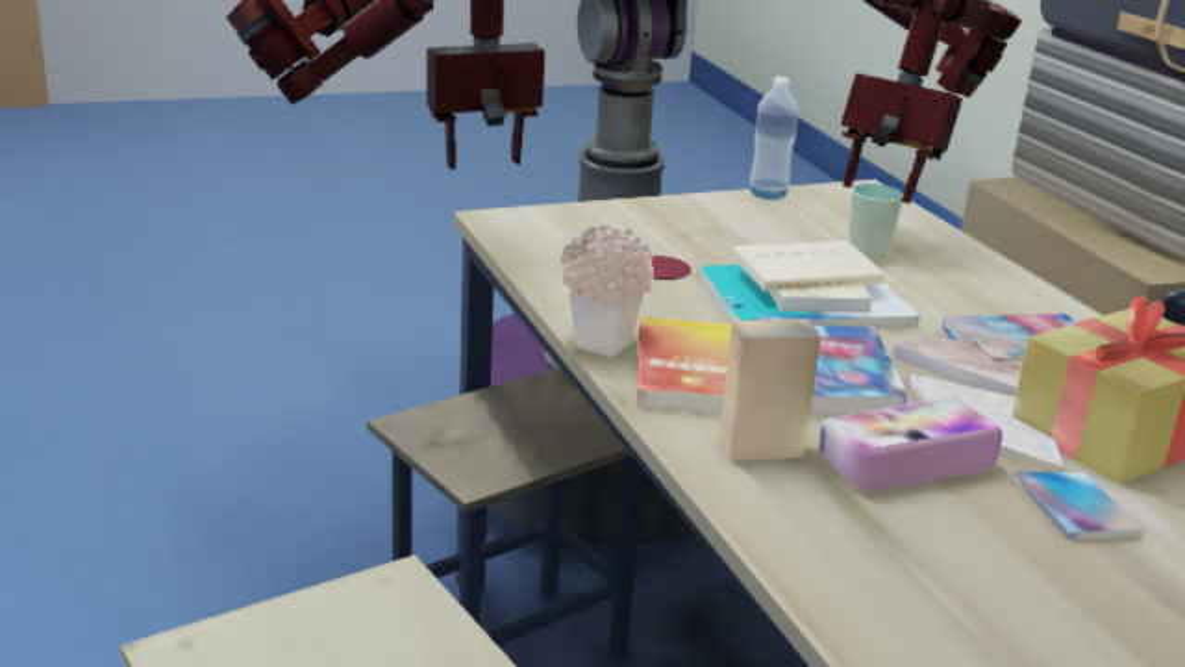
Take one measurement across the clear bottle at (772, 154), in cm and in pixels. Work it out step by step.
Physical size ≈ 18.9 cm
Opposite edges: (768, 199), (780, 89)
Size in pixels = √((780 - 768)² + (199 - 89)²) = 111 px
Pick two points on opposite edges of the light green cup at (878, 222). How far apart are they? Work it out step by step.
Physical size ≈ 7.1 cm
Opposite edges: (849, 218), (896, 225)
Size in pixels = √((896 - 849)² + (225 - 218)²) = 48 px
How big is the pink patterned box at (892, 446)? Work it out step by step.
Physical size ≈ 20.1 cm
Opposite edges: (824, 458), (1001, 428)
Size in pixels = √((1001 - 824)² + (458 - 428)²) = 180 px
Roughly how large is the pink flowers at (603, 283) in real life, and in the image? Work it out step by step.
Physical size ≈ 17.0 cm
Opposite edges: (590, 351), (615, 224)
Size in pixels = √((615 - 590)² + (351 - 224)²) = 129 px
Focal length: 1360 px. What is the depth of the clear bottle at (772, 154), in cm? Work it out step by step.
Distance from the camera = focal length · physical size / size in pixels = 1360 · 18.9 / 111 = 231.6 cm
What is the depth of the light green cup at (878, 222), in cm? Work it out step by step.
Distance from the camera = focal length · physical size / size in pixels = 1360 · 7.1 / 48 = 201.2 cm
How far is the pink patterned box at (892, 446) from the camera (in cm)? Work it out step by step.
Distance from the camera = focal length · physical size / size in pixels = 1360 · 20.1 / 180 = 151.9 cm
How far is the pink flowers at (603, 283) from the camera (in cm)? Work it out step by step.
Distance from the camera = focal length · physical size / size in pixels = 1360 · 17.0 / 129 = 179.2 cm
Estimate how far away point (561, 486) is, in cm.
238.2
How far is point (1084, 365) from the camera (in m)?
1.538
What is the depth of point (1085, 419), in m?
1.551
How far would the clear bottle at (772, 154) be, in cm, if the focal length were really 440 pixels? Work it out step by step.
Distance from the camera = focal length · physical size / size in pixels = 440 · 18.9 / 111 = 74.9 cm
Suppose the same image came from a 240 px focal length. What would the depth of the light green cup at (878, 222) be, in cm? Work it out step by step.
Distance from the camera = focal length · physical size / size in pixels = 240 · 7.1 / 48 = 35.5 cm
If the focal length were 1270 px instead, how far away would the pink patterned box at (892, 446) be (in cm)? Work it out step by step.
Distance from the camera = focal length · physical size / size in pixels = 1270 · 20.1 / 180 = 141.8 cm
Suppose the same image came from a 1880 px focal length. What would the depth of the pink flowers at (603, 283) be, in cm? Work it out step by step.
Distance from the camera = focal length · physical size / size in pixels = 1880 · 17.0 / 129 = 247.8 cm
